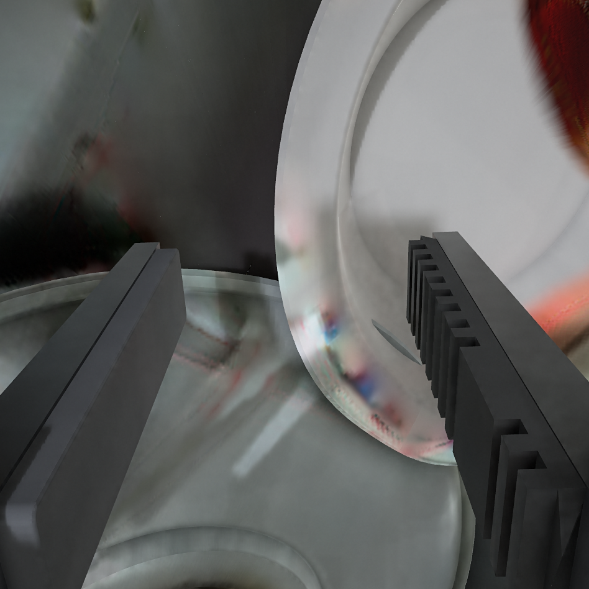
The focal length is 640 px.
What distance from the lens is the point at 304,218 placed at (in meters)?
0.13

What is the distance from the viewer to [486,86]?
18.3cm

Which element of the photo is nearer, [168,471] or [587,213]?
[168,471]

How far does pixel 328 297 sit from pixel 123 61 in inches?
2.77

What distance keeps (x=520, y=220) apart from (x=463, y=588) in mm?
130

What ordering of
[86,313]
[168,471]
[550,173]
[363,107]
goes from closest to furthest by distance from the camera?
[86,313] → [168,471] → [363,107] → [550,173]

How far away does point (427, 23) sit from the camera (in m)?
0.17

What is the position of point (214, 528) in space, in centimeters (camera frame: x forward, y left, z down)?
(15.9, 2.0, 5.8)

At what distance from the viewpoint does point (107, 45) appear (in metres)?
0.14

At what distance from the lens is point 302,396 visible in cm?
16.0

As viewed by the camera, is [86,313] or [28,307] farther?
[28,307]

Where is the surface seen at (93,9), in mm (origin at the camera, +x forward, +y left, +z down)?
(138, 43, -61)

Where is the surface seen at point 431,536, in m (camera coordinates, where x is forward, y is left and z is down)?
(0.206, -0.044, 0.078)

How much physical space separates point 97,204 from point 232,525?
3.37 inches

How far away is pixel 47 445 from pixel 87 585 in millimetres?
111

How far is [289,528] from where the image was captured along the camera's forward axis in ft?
0.56

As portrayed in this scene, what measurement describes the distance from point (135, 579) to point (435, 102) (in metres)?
0.14

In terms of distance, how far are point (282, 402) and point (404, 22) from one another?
0.10 m

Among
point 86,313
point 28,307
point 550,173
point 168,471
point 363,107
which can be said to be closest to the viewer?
point 86,313

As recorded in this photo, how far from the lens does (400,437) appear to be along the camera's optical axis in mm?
168

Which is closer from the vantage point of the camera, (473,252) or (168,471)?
(473,252)

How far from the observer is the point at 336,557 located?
0.18 meters

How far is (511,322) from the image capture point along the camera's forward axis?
0.06m
